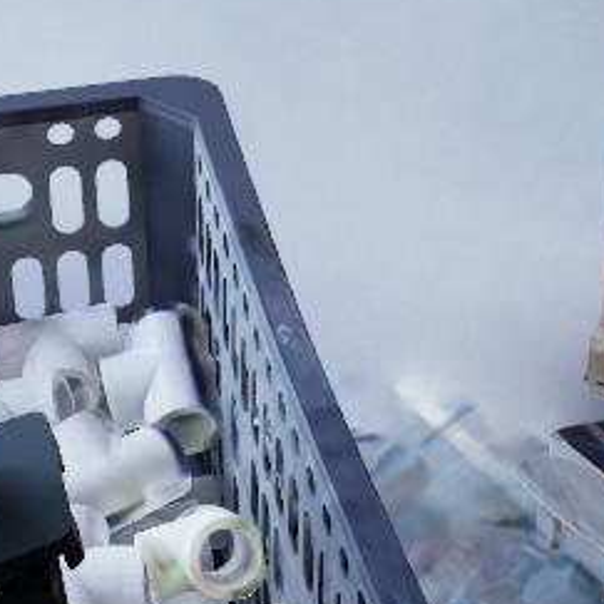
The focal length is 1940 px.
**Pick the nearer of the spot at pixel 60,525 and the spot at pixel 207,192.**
The spot at pixel 60,525

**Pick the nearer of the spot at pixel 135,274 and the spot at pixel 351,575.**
The spot at pixel 351,575

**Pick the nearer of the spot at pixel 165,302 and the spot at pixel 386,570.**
The spot at pixel 386,570

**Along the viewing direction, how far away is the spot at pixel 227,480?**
About 85.1cm

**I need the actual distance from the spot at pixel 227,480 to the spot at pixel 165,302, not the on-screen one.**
About 9.3cm

